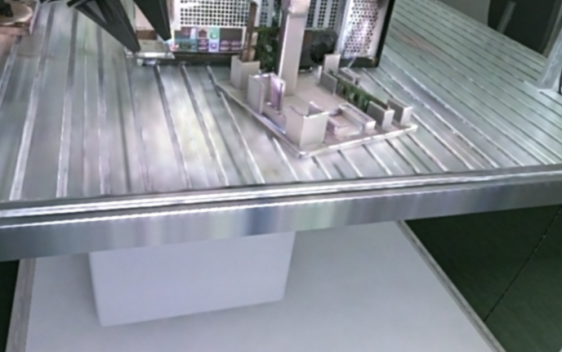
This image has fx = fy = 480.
Between the spot at (463, 323) and the green ram stick seen at (361, 104), which is nearer the lens?
Answer: The green ram stick seen at (361, 104).
Would you say the grey parts holder seen at (304, 103) sits under 100 cm away from the camera?
Answer: Yep.
What is the distance between the camera and the spot at (259, 187)?
Answer: Approx. 51.8 cm.
Q: distance between the spot at (241, 209) and the grey parts holder seen at (304, 103)?
Answer: Approx. 26.2 cm.
